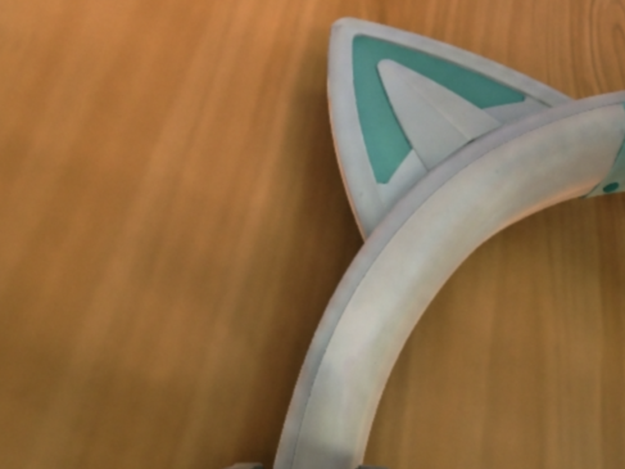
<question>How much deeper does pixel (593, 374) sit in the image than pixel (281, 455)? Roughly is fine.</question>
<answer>5 cm.</answer>
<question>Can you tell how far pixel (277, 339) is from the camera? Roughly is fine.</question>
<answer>13 cm.</answer>
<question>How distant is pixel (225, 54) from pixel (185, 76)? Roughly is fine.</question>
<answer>1 cm.</answer>
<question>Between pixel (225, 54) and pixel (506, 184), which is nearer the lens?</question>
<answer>Pixel (506, 184).</answer>
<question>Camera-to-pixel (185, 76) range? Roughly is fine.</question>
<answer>15 cm.</answer>
